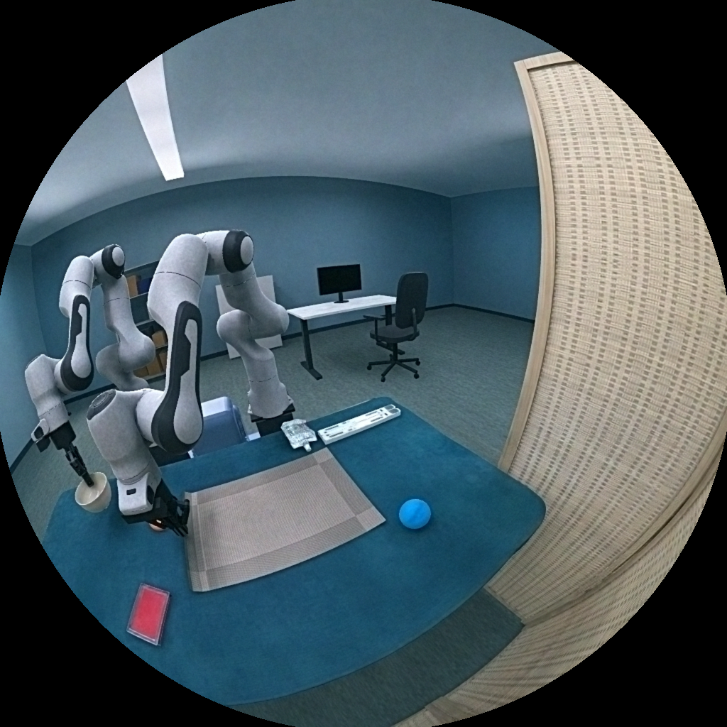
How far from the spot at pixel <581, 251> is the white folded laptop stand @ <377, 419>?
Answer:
That's roughly 718 mm.
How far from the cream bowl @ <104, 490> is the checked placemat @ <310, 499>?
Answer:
That's roughly 526 mm.
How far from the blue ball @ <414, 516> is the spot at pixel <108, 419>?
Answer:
That's roughly 553 mm.
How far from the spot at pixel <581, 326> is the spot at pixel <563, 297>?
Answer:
That's roughly 65 mm.
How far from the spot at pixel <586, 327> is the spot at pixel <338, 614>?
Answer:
That's roughly 673 mm.
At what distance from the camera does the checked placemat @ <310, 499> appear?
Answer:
Roughly 531 mm from the viewpoint.
